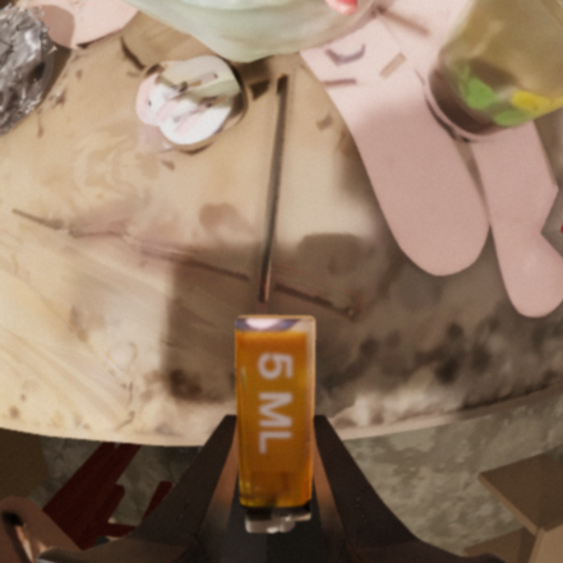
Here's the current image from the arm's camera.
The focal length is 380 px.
How far are the pincers' tips from the pink insole at (401,127)? Measure in inches. A rough figure will do. Don't use digits.
=> six inches
Say whether I should move up or down, in my camera's view, to point at the drinking glass at (548,4).
=> up
Identify whether the drinking glass at (548,4) is left or right of the gripper in the image.
=> right
How far from the camera would you say the drinking glass at (548,4) is? Measure in inches. A rough figure will do. Don't use digits.
=> three inches
